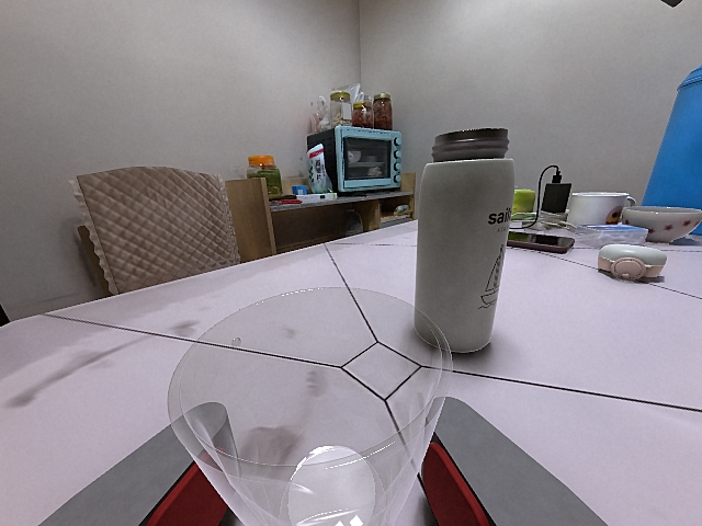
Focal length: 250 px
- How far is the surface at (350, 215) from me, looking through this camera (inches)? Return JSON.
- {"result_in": 48.4}
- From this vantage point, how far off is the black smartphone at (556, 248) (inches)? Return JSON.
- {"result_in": 16.5}
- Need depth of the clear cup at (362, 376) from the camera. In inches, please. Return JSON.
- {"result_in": 4.9}
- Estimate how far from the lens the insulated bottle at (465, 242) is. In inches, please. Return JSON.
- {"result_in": 6.7}
